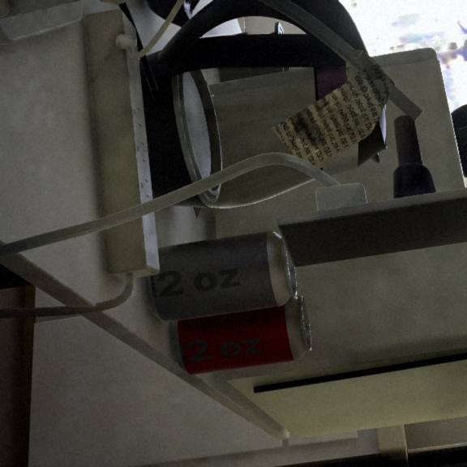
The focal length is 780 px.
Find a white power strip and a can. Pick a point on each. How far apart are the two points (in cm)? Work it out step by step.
White power strip: pixel (104, 27), depth ≈ 59.7 cm
Can: pixel (255, 271), depth ≈ 64.2 cm
Difference across the image ≈ 22.1 cm
Depth difference = 64.2 - 59.7 = 4.5 cm
Distance = √(difference across the image² + depth difference²) = √(22.1² + 4.5²) = 22.6 cm
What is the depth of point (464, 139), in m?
0.999
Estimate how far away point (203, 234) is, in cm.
91.6
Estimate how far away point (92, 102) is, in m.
0.588
